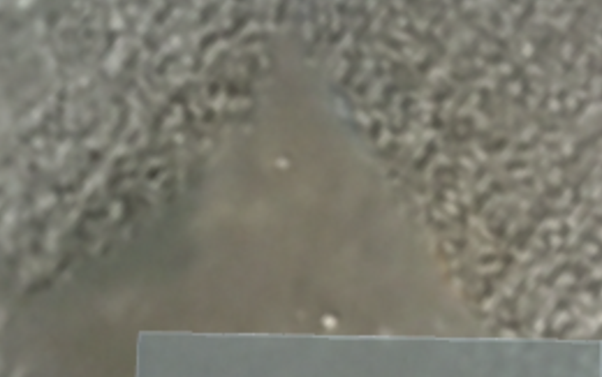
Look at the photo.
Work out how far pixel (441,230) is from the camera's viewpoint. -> 18.0cm
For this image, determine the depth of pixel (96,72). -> 19.5cm
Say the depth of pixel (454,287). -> 17.8cm
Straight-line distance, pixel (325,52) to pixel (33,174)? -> 7.6cm
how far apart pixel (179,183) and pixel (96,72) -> 3.4cm
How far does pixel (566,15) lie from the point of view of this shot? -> 18.7cm
